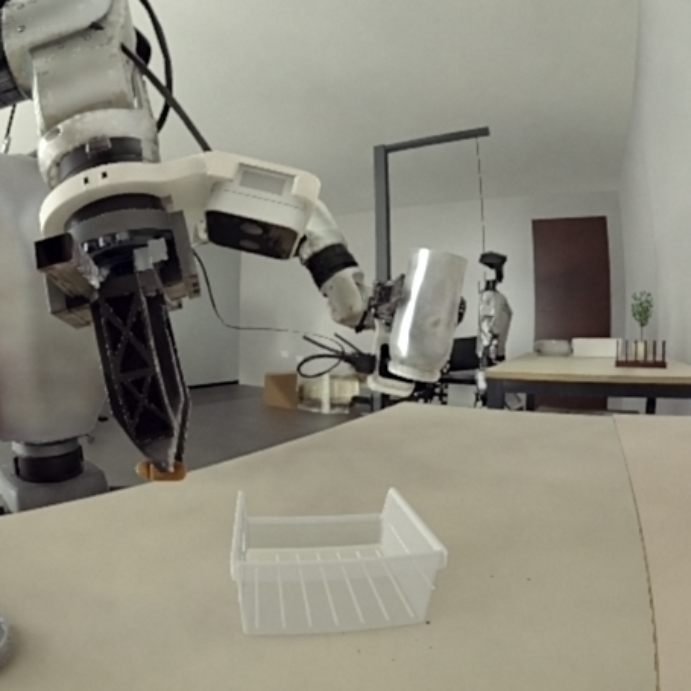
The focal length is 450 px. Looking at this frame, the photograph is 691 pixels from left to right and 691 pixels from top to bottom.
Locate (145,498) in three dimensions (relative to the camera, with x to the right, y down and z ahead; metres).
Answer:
(-0.161, 0.129, 0.331)

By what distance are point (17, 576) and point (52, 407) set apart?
0.841ft

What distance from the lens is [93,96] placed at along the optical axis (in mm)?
152

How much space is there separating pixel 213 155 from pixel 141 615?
0.718ft

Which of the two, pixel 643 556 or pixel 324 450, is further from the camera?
pixel 324 450

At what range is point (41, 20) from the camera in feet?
0.451

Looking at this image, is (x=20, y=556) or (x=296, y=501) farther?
(x=296, y=501)

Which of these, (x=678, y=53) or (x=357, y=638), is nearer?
(x=357, y=638)

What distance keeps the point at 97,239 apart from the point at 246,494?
27.8 centimetres

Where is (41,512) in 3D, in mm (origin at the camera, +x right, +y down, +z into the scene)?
(-222, 131, 268)

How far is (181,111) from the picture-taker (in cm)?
20.1

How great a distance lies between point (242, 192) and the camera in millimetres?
169

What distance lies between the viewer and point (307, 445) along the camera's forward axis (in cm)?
53.7

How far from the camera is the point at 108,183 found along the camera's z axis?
144 mm

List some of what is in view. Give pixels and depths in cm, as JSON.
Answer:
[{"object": "translucent box", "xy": [280, 585], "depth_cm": 17.8}, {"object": "cylindrical container", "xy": [430, 333], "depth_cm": 36.8}]

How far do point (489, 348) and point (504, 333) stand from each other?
0.614 feet

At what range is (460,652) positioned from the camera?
17.1 cm

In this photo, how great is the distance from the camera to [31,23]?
0.446ft
